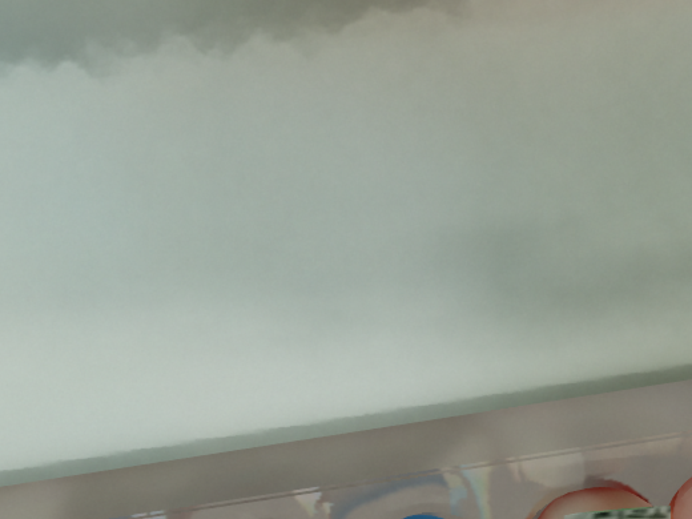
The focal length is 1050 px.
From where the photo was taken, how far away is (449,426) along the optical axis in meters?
0.22

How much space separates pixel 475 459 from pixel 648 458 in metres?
0.03

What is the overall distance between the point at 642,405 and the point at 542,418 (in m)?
0.02

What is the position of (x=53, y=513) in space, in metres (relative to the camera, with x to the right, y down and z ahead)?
(-0.060, 0.052, 0.209)

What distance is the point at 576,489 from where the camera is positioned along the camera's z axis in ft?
0.68

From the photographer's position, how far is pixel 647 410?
8.51 inches

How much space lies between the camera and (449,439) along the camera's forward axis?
0.708 ft

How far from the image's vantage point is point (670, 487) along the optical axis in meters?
0.21

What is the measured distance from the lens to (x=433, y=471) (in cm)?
20.6

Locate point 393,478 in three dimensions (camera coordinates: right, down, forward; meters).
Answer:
(0.009, 0.043, 0.206)

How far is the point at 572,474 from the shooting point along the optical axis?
0.680 ft

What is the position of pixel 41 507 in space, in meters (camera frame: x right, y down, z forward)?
(-0.063, 0.052, 0.212)

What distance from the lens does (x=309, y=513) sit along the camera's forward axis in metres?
0.21

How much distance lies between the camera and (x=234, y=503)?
0.20 m
